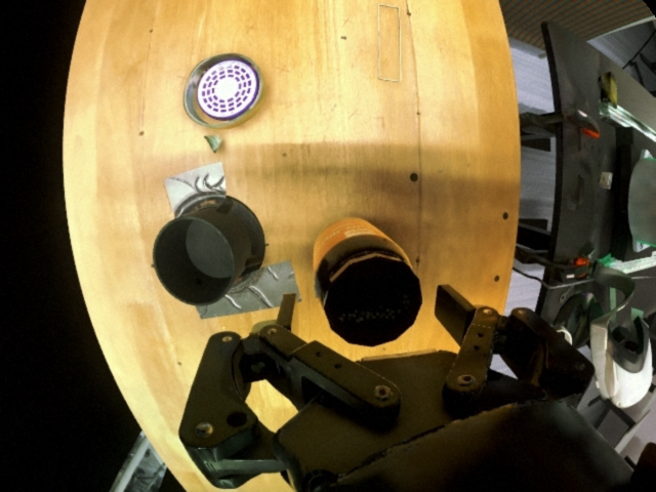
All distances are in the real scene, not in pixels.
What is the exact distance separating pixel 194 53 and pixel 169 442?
59.9 cm

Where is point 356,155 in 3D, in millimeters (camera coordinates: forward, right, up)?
(262, 28, 90)

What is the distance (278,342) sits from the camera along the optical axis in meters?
0.099

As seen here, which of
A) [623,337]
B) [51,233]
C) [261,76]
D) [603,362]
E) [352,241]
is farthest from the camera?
[51,233]

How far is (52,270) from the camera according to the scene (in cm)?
37.5

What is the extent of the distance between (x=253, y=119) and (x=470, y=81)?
245mm

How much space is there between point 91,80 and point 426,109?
1.361 ft

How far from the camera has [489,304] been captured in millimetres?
314

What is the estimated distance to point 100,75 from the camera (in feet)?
0.702

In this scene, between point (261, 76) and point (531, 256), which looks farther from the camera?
point (531, 256)

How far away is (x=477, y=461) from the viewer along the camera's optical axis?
2.7 centimetres

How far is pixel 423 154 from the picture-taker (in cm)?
26.5

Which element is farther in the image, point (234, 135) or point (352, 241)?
point (234, 135)

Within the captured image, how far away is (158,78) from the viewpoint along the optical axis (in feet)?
0.743

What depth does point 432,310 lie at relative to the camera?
309mm

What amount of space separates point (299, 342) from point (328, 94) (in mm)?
238

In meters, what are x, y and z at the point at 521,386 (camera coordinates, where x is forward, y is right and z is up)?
(0.068, 0.065, -0.047)
